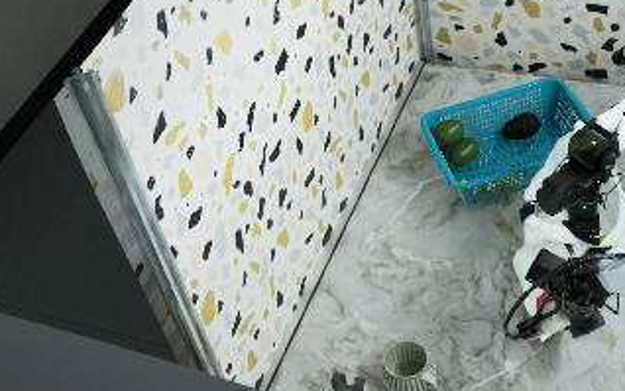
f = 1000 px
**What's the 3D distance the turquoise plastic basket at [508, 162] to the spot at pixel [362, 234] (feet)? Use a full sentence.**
The real-world distance between the turquoise plastic basket at [508, 162] and the spot at pixel [362, 234] is approximately 1.3 ft.

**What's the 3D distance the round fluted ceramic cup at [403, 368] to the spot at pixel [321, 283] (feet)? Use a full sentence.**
The real-world distance between the round fluted ceramic cup at [403, 368] and the spot at pixel [321, 283] is approximately 1.0 ft.

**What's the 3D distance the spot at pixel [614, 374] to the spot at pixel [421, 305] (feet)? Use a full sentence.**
The real-world distance between the spot at pixel [614, 374] and the spot at pixel [421, 305] is approximately 1.3 ft.

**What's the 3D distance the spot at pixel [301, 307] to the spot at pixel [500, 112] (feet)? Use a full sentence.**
The real-world distance between the spot at pixel [301, 307] and the spot at pixel [500, 112] is approximately 2.2 ft.

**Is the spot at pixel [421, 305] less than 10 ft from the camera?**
yep

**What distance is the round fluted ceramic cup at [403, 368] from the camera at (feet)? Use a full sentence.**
From where the picture was taken, the round fluted ceramic cup at [403, 368] is about 6.5 ft away.

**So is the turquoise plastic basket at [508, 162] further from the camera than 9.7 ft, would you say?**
nope

